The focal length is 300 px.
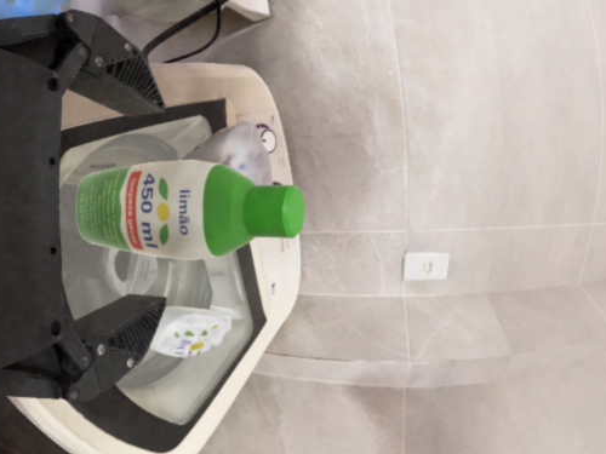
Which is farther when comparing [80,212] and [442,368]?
[442,368]

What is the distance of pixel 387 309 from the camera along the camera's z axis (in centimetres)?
74.1

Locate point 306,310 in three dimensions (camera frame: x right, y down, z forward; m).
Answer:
(0.010, 0.220, 0.776)

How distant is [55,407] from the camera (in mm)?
196

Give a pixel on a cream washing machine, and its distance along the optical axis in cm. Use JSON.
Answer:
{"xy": [276, 274], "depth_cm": 66.0}

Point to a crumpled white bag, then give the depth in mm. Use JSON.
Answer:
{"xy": [184, 338], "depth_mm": 316}

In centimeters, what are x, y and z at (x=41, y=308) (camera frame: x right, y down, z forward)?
(-6.7, 2.2, 5.5)

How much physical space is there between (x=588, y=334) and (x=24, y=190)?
91.3 centimetres

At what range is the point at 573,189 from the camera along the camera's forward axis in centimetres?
57.0

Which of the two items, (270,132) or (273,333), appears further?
(273,333)

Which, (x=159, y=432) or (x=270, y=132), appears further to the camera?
(x=270, y=132)

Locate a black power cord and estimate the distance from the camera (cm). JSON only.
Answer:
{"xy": [219, 22], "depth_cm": 43.4}

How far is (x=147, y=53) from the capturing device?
1.541 ft

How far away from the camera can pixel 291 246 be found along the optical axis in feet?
2.260

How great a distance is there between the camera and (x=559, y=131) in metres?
0.534

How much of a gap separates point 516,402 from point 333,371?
43.2cm

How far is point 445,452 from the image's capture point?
418 mm

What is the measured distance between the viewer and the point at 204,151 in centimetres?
32.2

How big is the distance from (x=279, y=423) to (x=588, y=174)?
96.4cm

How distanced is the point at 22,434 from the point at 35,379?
0.821m
